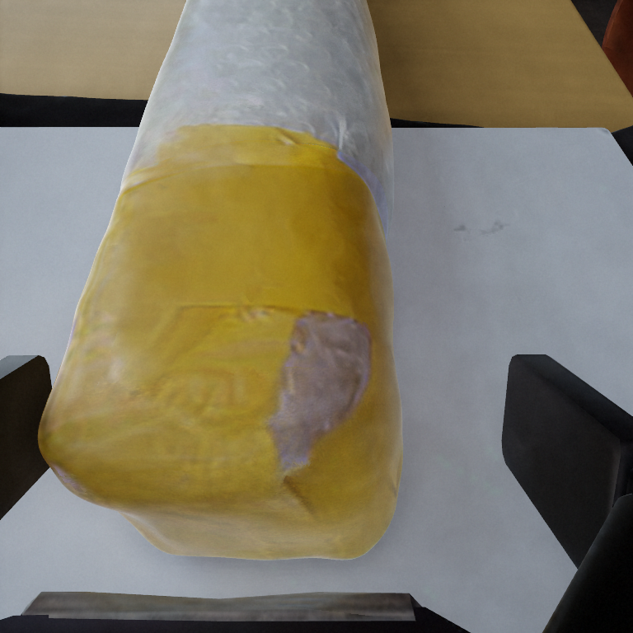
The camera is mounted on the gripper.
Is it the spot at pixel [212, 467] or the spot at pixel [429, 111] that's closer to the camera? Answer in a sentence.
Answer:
The spot at pixel [212, 467] is nearer.
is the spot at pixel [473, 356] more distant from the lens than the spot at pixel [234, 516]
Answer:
yes
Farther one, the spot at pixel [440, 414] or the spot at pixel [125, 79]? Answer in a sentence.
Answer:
The spot at pixel [125, 79] is further away.
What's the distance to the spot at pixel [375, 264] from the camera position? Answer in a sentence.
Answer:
I'd estimate 11.3 cm.
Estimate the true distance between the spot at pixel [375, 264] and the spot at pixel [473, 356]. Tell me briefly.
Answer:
Roughly 6.5 cm.
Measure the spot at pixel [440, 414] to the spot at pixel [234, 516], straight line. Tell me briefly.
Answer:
About 7.8 cm.
